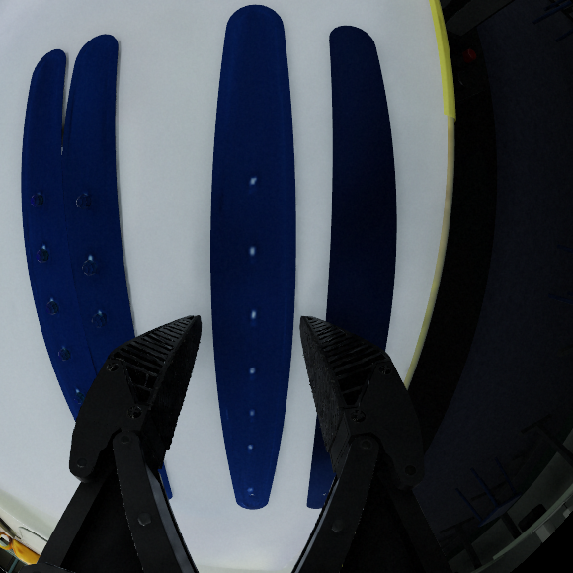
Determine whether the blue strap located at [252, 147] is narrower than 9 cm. yep
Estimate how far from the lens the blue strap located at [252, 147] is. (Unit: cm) roughly 13.5 cm
